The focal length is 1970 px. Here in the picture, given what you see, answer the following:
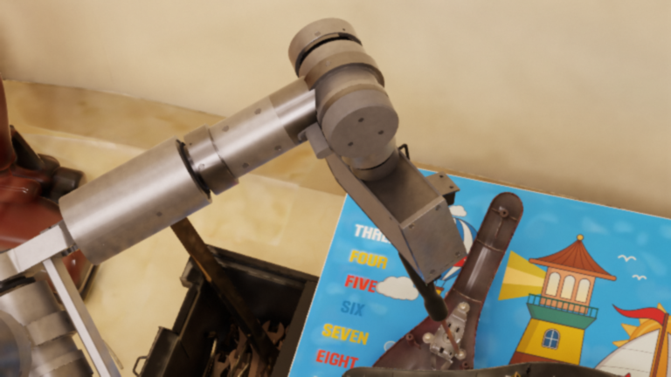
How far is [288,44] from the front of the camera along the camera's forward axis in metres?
2.073

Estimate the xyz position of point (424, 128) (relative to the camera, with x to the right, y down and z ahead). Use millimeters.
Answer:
(96, -65, 2139)

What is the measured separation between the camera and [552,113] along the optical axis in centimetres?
203.8

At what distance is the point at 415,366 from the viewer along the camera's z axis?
1.896 m

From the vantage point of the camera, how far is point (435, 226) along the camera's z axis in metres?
1.606

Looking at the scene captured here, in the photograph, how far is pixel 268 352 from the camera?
2.158 metres

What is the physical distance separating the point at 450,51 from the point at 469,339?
305 mm

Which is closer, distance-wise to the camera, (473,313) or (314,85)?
(314,85)

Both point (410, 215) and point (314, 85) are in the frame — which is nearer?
point (314, 85)

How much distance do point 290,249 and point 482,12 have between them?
0.481 meters

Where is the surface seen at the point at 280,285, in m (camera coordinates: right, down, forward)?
(-0.061, 0.107, 2.153)

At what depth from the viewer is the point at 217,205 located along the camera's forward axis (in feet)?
7.613

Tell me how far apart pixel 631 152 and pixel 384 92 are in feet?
2.118

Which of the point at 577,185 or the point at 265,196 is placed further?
the point at 265,196

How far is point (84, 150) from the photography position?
2368 millimetres

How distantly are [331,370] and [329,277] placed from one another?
103 mm

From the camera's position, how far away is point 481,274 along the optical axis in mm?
1891
